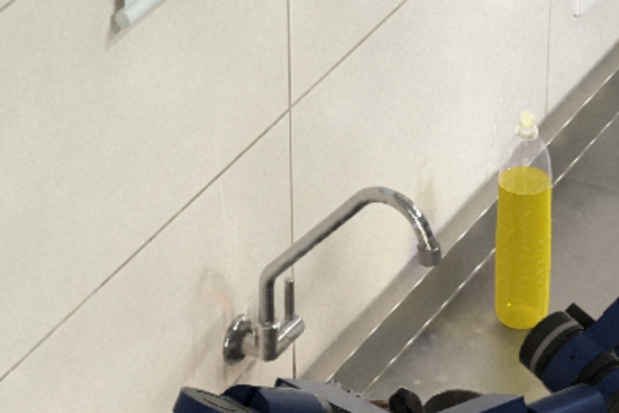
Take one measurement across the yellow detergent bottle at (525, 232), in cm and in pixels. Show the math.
Physical size ≈ 5.7 cm
Edge pixels: (495, 232), (550, 233)
Size in the image = √((550 - 495)² + (233 - 232)²) = 55 px
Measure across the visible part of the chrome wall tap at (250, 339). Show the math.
Physical size ≈ 6.0 cm
Edge pixels: (224, 339), (287, 339)
Size in the image = 287 - 224 = 63 px
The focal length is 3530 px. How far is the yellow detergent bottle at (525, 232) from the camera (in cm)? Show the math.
Distance = focal length × physical size / size in the image = 3530 × 5.7 / 55 = 365.8 cm
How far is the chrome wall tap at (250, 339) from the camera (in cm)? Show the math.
Distance = focal length × physical size / size in the image = 3530 × 6.0 / 63 = 336.2 cm
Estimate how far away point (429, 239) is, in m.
3.15
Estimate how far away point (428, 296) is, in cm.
368.7
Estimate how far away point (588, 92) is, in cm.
398.5
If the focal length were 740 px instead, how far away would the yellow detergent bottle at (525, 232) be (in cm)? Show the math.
Distance = focal length × physical size / size in the image = 740 × 5.7 / 55 = 76.7 cm
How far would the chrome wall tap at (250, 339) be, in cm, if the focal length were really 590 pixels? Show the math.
Distance = focal length × physical size / size in the image = 590 × 6.0 / 63 = 56.2 cm
